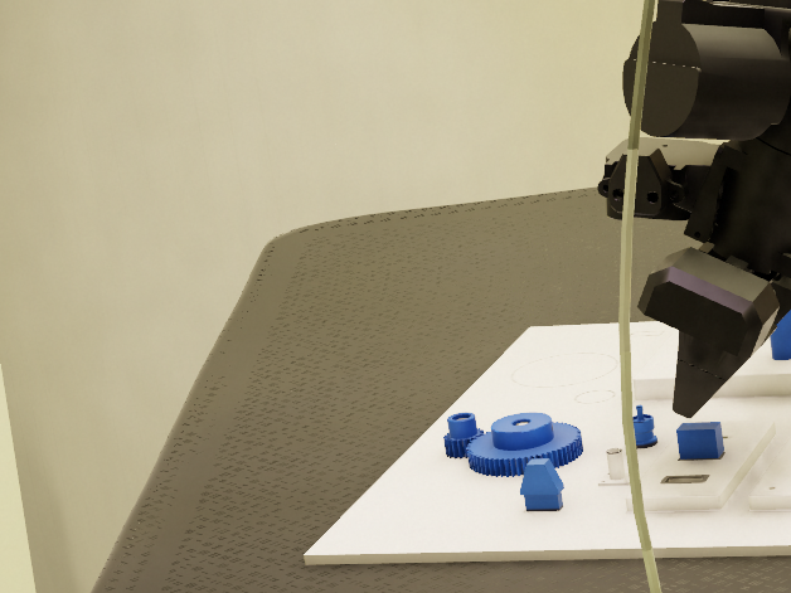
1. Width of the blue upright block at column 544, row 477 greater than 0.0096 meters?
yep
